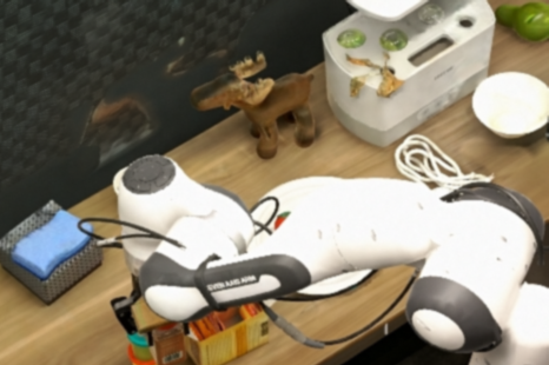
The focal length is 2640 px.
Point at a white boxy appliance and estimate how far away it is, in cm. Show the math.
Position in the image: (427, 33)
Edges: (331, 54), (484, 28)
Span in pixels = √((484 - 331)² + (54 - 28)²) = 155 px
Actual span ≈ 23.4 cm
Distance = focal length × actual span / span in pixels = 2640 × 23.4 / 155 = 398.6 cm
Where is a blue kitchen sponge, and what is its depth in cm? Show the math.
Position in the image: (43, 257)
Edges: (37, 229), (65, 261)
Span in pixels = √((65 - 37)² + (261 - 229)²) = 43 px
Actual span ≈ 6.4 cm
Distance = focal length × actual span / span in pixels = 2640 × 6.4 / 43 = 392.9 cm
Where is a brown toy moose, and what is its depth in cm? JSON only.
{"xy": [255, 98], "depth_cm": 390.7}
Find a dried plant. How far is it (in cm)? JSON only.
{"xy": [388, 87], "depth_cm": 389.7}
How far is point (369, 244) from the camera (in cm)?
311.3
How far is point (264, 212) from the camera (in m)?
3.940
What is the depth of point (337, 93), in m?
3.998
